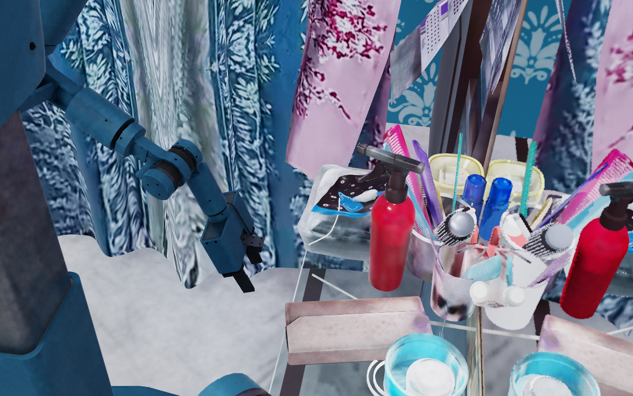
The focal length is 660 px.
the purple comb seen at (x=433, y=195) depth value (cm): 90
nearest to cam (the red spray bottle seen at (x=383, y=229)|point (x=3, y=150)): point (x=3, y=150)
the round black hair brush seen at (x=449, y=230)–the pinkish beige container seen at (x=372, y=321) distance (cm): 16
